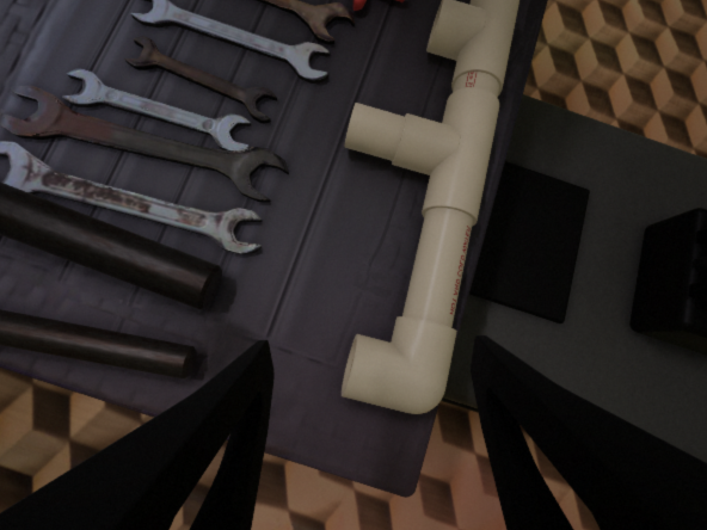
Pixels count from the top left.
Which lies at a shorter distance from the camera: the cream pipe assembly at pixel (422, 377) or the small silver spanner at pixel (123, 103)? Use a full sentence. The cream pipe assembly at pixel (422, 377) and the small silver spanner at pixel (123, 103) differ in depth, and the closer of them is the cream pipe assembly.
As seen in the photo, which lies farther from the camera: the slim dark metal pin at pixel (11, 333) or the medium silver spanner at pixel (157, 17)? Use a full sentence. Out of the slim dark metal pin at pixel (11, 333) and the medium silver spanner at pixel (157, 17), the one further from the camera is the medium silver spanner.
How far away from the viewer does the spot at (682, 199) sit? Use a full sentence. The range from the camera to the spot at (682, 199) is 59.4 cm.
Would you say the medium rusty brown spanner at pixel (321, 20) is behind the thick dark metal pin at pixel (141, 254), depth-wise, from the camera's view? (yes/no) Yes
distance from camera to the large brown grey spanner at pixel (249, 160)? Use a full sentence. Relative to the camera, the large brown grey spanner at pixel (249, 160) sits at a depth of 28.9 cm.
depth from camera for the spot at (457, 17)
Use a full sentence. Relative to the camera, the spot at (457, 17) sits at a depth of 29.4 cm.
